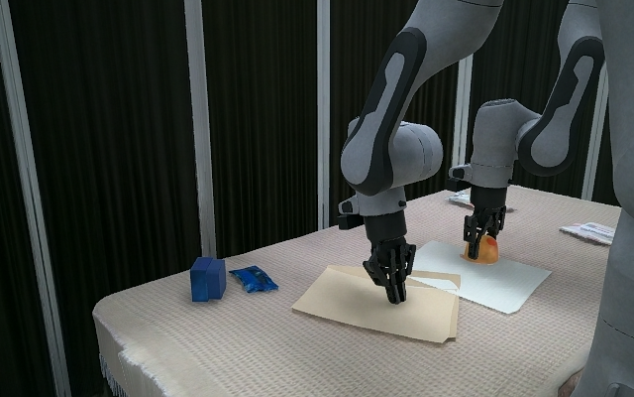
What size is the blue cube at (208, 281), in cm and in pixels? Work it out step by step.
Real span ≈ 8.5 cm
Edges: (208, 257), (208, 300)
Apparent span = 300 - 257 = 43 px
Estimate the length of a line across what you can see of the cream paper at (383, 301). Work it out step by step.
Real span ≈ 29.0 cm
Edges: (304, 294), (458, 309)
Apparent span = √((458 - 304)² + (309 - 294)²) = 155 px
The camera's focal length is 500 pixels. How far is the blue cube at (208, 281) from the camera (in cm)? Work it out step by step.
Distance = focal length × real span / apparent span = 500 × 8.5 / 43 = 98.8 cm
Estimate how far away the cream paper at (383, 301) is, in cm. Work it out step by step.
Distance = focal length × real span / apparent span = 500 × 29.0 / 155 = 93.5 cm
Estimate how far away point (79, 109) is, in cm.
124.6
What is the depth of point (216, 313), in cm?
91.6
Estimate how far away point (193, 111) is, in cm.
151.3
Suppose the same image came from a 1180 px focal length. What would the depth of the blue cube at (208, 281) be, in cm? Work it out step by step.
Distance = focal length × real span / apparent span = 1180 × 8.5 / 43 = 233.3 cm
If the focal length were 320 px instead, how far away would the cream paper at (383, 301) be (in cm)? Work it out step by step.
Distance = focal length × real span / apparent span = 320 × 29.0 / 155 = 59.9 cm
